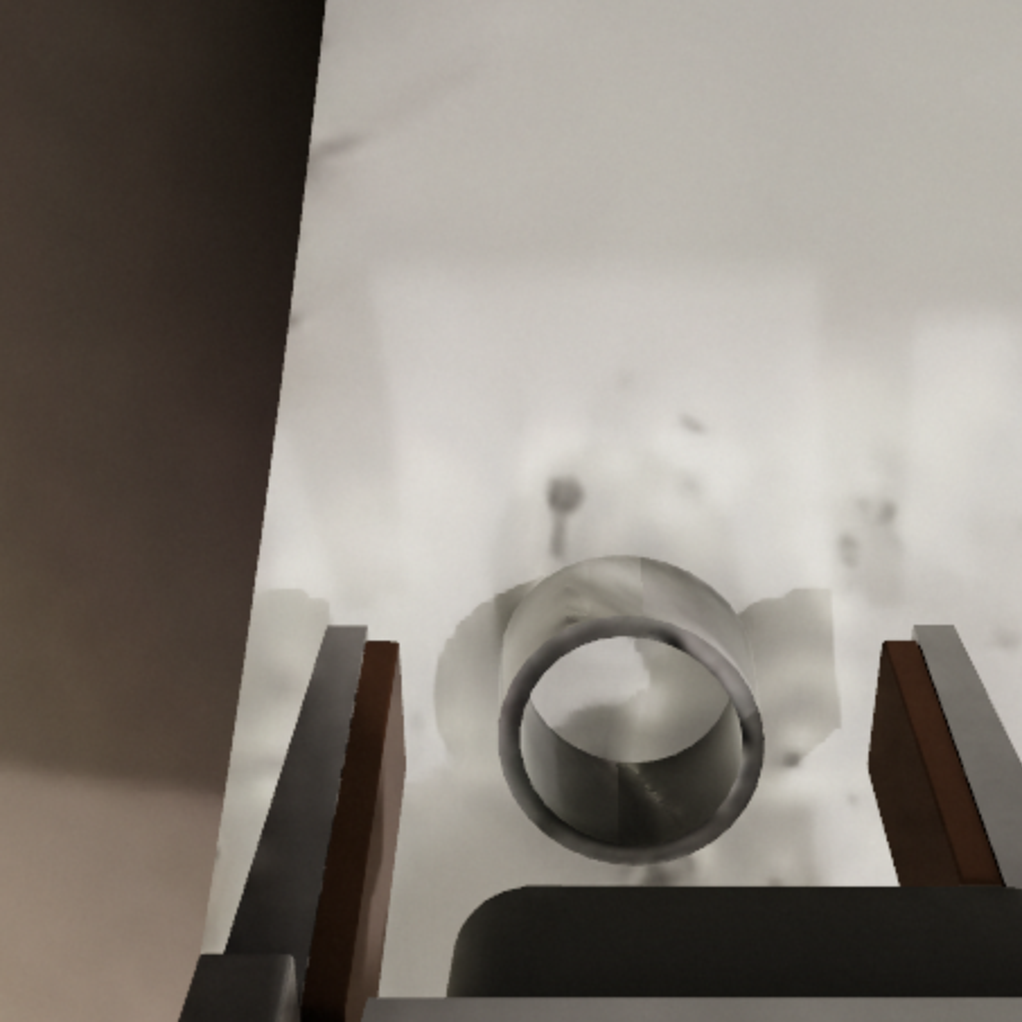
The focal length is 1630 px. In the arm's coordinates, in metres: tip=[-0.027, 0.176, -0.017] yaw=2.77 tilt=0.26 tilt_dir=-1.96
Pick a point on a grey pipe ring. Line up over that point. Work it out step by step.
Grey pipe ring: pixel (684, 619)
Spot straight below the gripper: (628, 643)
Gap right in the picture: about 0.005 m
Gap up in the picture: about 0.007 m
Picture right, in the arm's axes = (cos(yaw), sin(yaw)) = (cos(2.77), sin(2.77)) = (-0.932, 0.363)
Picture up, in the arm's axes = (-sin(yaw), cos(yaw)) = (-0.363, -0.932)
Move = gap right * picture right + gap up * picture up = 0.005 * (-0.932, 0.363) + 0.007 * (-0.363, -0.932) = (-0.007, -0.005) m
Goal = tip + move = (-0.027, 0.176) + (-0.007, -0.005) = (-0.034, 0.171) m
Length of the move = sqrt((-0.007)^2 + (-0.005)^2) = 0.009 m
Lined up to begin with (within 0.02 m)? 0.009 < 0.02, so yes
